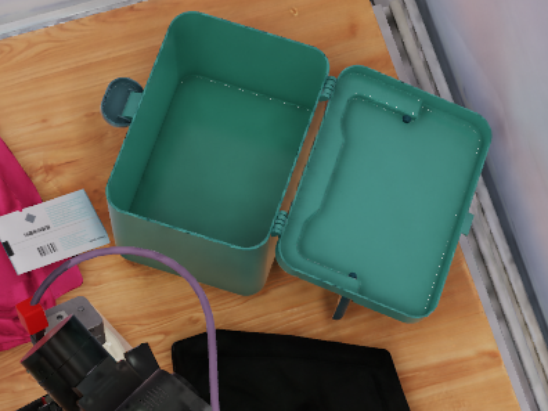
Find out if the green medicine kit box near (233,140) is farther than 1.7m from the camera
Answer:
Yes.
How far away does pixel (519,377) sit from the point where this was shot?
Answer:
2.38m.
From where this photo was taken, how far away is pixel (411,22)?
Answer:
2.57m.
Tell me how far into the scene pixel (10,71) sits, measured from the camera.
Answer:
2.48m.
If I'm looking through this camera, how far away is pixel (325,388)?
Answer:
2.33m.
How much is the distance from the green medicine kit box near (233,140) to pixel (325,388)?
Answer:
0.27m.
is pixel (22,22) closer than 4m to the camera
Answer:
Yes.
